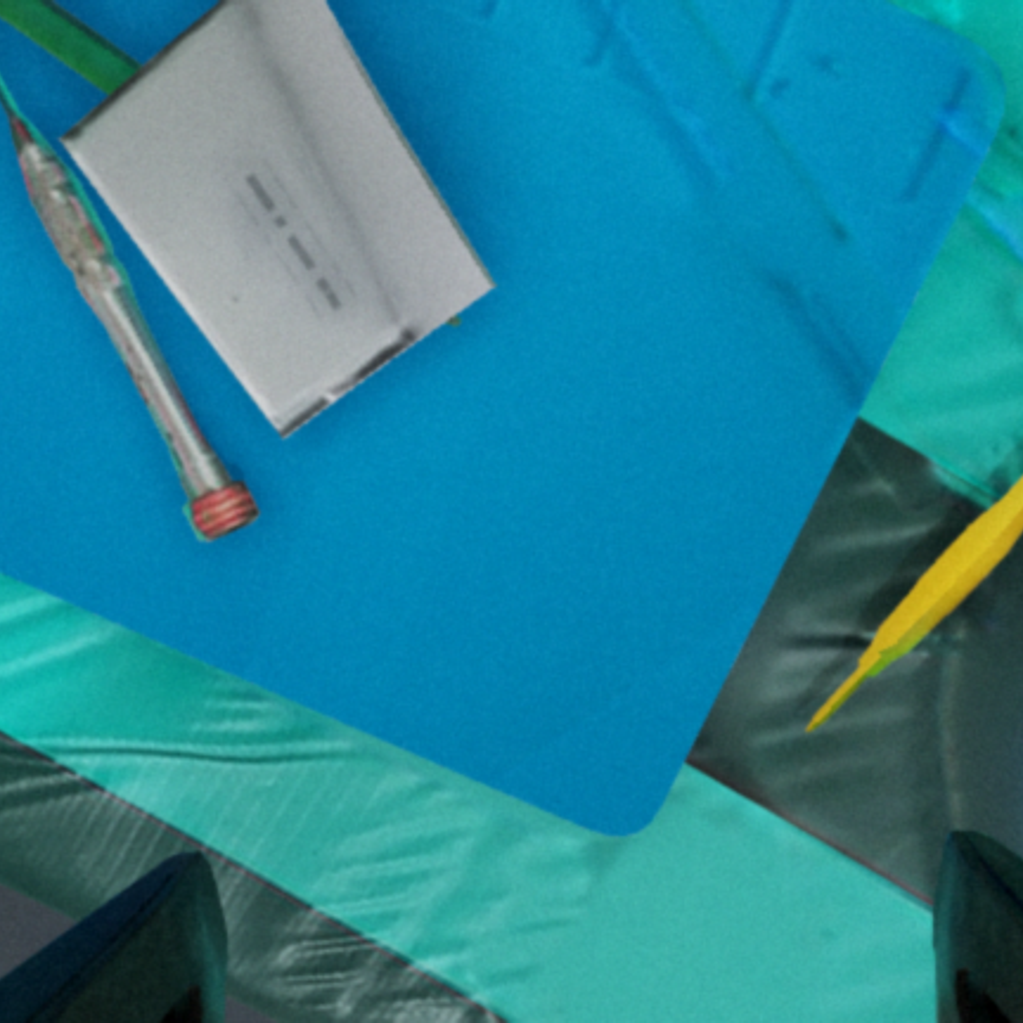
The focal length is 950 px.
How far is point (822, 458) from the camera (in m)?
0.20
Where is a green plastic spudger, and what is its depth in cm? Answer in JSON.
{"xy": [91, 58], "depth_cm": 19.1}
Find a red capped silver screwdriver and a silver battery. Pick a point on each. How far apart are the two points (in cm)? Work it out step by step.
Red capped silver screwdriver: at (105, 294), depth ≈ 20.7 cm
Silver battery: at (309, 174), depth ≈ 19.1 cm
Gap in the image plane ≈ 5.3 cm
Depth gap = 20.7 - 19.1 = 1.6 cm
Total distance = √(gap in the image plane² + depth gap²) = √(5.3² + 1.6²) = 5.5 cm
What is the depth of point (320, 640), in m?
0.23
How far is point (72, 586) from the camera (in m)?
0.24
